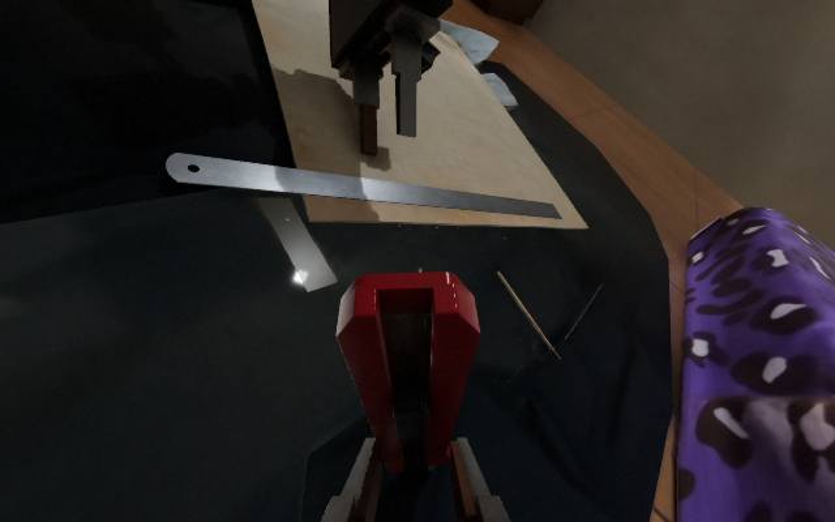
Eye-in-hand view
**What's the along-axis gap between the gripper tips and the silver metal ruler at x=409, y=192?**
7.6 in

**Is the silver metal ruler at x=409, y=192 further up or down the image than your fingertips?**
up

